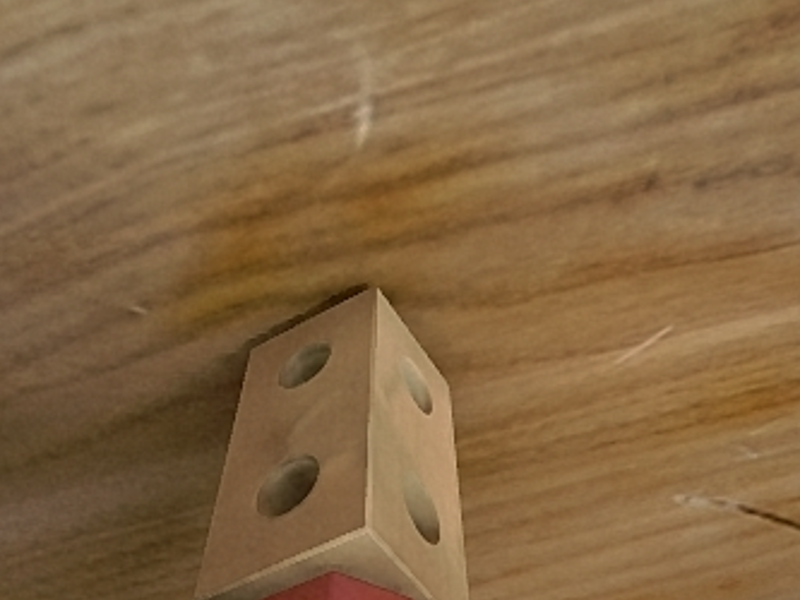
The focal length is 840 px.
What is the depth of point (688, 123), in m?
0.150
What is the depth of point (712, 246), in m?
0.163
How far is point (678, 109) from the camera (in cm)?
14.8
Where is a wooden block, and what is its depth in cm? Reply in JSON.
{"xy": [366, 447], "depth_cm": 12.5}
